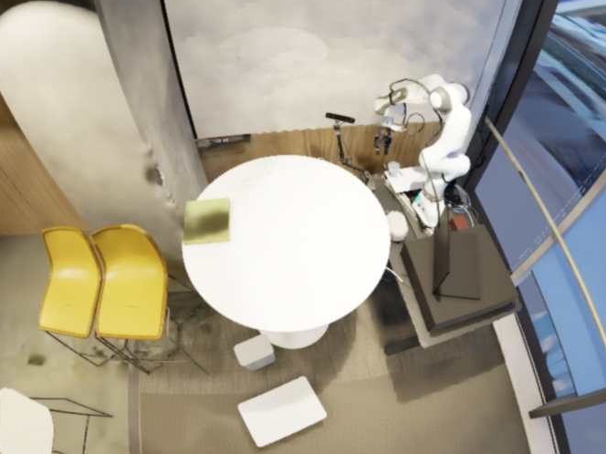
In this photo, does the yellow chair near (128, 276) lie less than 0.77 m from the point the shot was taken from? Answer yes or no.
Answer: No.
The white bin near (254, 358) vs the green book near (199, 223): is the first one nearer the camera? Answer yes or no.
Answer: No.
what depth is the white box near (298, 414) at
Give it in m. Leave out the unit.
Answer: 1.80
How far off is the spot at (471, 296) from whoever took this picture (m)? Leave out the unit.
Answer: 1.37
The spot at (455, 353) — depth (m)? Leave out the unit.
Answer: 2.10
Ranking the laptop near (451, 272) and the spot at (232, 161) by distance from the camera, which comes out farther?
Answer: spot at (232, 161)
